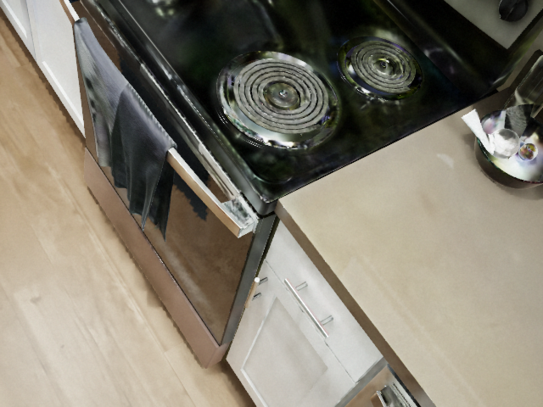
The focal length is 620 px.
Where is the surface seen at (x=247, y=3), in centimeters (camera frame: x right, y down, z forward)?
(-5.2, -42.8, 132.8)

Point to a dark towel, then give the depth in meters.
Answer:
[131,125], 1.231 meters

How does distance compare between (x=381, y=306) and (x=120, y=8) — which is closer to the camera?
(x=381, y=306)

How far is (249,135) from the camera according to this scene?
112.4 centimetres

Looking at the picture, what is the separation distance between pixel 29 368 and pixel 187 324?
45.1cm

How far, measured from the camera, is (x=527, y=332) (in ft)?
3.315

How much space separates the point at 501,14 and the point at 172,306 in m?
1.150

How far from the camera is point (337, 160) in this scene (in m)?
1.129

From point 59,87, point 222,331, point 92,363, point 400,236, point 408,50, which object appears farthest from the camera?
point 59,87

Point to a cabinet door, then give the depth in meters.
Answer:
(277, 376), 1.457 meters

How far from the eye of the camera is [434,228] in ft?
3.579

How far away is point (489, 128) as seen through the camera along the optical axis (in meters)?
1.227

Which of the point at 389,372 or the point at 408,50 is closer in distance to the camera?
the point at 389,372

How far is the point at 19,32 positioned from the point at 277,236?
153.1cm

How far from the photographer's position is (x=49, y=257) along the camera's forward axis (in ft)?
6.249

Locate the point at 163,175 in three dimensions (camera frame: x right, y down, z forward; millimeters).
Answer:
(-225, -57, 1289)

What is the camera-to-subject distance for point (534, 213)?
115.4cm

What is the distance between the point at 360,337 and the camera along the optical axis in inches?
40.97

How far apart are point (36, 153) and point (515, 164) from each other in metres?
1.555
